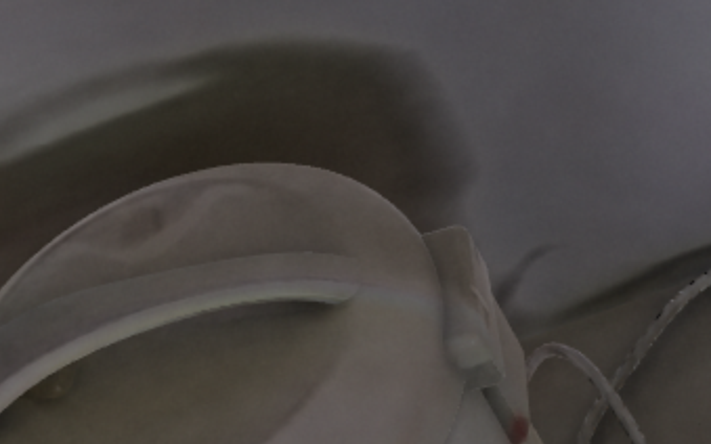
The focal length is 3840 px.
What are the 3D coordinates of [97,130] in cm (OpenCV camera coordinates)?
(-11.2, -4.0, 167.5)

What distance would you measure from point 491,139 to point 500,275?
0.280 feet

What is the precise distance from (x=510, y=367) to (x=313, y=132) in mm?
164

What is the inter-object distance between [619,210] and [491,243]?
60 mm

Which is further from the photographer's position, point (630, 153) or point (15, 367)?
point (630, 153)

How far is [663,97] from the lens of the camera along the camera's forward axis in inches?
66.80

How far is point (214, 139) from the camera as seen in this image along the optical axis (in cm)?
168.6

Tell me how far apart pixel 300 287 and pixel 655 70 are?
0.784 feet

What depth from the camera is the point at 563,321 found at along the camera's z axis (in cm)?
178.7

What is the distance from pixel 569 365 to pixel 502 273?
0.176 feet

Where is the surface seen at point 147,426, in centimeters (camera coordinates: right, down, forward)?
(-8.3, 8.2, 153.8)

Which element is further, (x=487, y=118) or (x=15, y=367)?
(x=487, y=118)

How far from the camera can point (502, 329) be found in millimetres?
1594

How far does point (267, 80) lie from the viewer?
65.57 inches

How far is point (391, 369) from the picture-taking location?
1.512m

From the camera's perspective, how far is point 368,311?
152.5 centimetres

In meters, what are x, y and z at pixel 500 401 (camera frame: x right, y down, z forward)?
(0.059, 0.073, 1.571)

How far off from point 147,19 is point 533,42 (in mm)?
169

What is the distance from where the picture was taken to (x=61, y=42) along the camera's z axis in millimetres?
1638

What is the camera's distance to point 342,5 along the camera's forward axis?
5.382 feet
